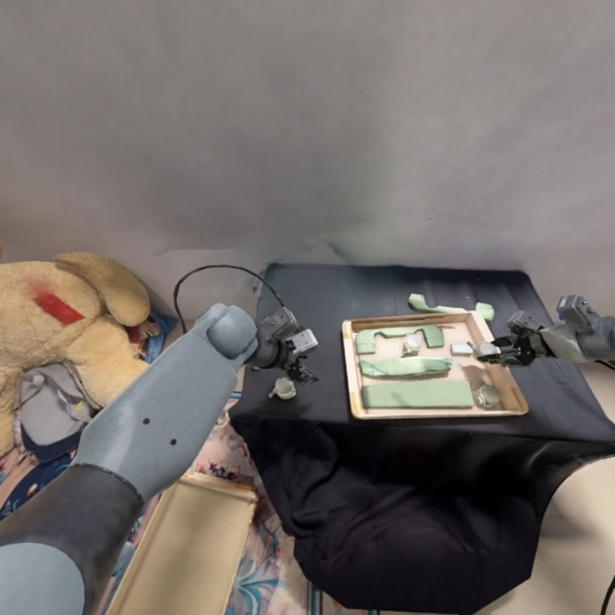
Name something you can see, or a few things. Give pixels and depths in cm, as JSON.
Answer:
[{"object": "long green bar", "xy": [460, 392], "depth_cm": 71.3}, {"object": "grey bag", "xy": [60, 393], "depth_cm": 102.9}, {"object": "long green strip", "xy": [392, 370], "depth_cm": 74.8}]

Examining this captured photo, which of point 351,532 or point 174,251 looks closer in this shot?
point 351,532

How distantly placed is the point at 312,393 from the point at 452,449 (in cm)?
39.1

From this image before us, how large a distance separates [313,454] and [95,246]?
1.071 meters

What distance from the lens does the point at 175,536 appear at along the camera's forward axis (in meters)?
0.799

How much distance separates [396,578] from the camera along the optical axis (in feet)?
2.206

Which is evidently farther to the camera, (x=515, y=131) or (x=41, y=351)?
(x=41, y=351)

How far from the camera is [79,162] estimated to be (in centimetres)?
80.9

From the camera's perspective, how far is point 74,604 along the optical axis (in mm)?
151

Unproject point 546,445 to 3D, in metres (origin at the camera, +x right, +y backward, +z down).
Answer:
(0.582, -0.684, 0.336)

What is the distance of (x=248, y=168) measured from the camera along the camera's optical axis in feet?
2.610

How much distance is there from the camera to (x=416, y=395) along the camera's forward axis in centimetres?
71.3

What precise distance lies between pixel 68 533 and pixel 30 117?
1010mm

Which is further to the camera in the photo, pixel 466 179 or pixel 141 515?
pixel 141 515

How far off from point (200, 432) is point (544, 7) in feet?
2.997

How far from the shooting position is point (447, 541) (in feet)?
2.353

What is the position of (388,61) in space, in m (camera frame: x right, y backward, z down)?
(0.173, -0.597, -0.523)

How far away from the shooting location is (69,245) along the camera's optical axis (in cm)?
106.5
